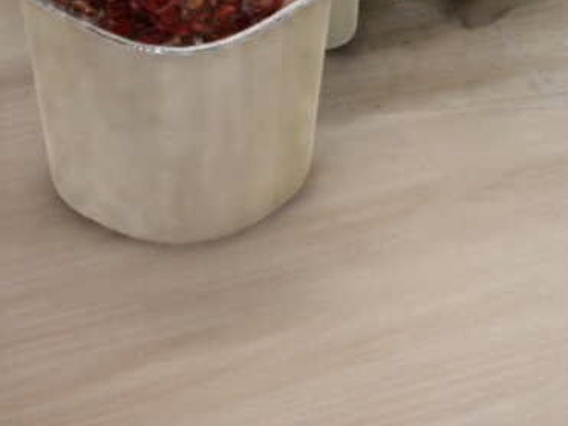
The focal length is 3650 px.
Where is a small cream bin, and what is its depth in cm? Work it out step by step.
Location: (117, 137)
Edges: (39, 113), (316, 114)
Size in the image = sqrt((316 - 39)^2 + (114 - 113)^2) = 277 px
Actual size: about 14.1 cm
Distance = focal length * actual size / size in the image = 3650 * 14.1 / 277 = 185.8 cm
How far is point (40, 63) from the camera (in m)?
1.844
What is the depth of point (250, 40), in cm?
179.8
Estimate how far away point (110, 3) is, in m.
1.831
